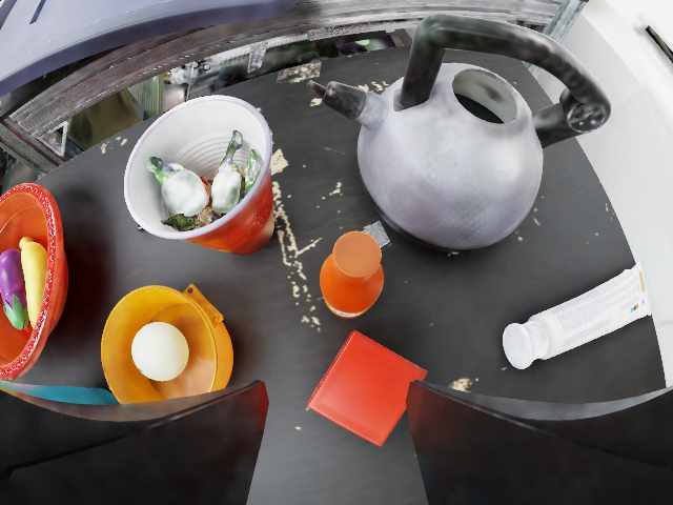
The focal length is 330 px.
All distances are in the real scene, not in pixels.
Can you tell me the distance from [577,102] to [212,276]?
0.26m

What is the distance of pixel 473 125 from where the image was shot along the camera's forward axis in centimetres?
15.3

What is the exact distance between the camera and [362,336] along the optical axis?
0.17 metres

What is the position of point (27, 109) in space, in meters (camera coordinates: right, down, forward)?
(-0.322, -0.148, 0.207)

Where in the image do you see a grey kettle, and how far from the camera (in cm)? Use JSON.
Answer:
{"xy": [415, 143], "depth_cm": 17.1}

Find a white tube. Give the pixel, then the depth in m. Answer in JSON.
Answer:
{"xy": [620, 294], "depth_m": 0.195}

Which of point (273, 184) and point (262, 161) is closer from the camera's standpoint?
point (262, 161)

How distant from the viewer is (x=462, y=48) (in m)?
0.12

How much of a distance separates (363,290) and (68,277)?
267 millimetres

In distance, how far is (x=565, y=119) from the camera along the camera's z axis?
0.480ft

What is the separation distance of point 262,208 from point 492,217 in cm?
13.3

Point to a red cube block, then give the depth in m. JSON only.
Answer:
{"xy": [373, 385], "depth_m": 0.162}

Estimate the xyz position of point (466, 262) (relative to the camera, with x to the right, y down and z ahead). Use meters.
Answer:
(0.095, 0.007, 0.227)

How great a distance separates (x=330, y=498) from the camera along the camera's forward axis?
0.18 metres

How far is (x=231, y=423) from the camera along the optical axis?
65 millimetres

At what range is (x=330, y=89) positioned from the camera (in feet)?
0.57

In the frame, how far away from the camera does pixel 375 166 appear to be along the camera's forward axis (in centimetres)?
19.8

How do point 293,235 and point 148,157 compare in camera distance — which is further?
point 293,235

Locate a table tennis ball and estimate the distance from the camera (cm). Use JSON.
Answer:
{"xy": [167, 348], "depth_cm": 17.6}

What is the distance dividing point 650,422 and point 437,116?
0.563 ft

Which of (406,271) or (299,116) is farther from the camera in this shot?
(299,116)

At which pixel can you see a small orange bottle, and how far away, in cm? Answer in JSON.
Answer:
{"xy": [335, 294], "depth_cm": 14.6}
